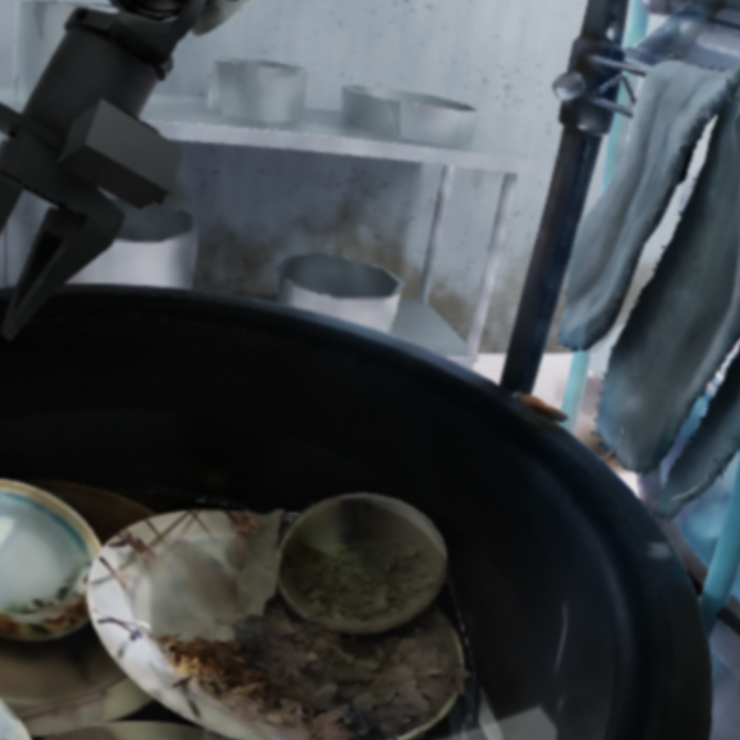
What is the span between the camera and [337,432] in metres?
0.541

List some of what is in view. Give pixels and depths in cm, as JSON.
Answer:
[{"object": "grey cloth rag", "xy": [701, 254], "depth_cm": 31.2}]

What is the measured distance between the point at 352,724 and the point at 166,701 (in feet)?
0.282

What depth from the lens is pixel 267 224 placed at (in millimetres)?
2210

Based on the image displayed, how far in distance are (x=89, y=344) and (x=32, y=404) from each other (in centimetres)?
6.2

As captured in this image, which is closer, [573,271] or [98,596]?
[98,596]

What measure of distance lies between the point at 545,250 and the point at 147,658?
325 mm

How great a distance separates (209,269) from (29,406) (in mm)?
1764

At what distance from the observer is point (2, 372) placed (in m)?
0.483

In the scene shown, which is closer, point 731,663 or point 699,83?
point 699,83

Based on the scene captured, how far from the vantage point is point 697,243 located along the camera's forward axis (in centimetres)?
31.4

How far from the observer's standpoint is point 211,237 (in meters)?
2.174

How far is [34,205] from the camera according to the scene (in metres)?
1.958

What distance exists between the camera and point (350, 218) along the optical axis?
2.284m

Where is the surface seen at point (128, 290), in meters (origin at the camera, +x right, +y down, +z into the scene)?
(-0.179, -0.057, 0.532)

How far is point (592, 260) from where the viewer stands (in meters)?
0.381

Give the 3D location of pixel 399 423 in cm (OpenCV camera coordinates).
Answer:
(2.0, 3.7, 51.2)
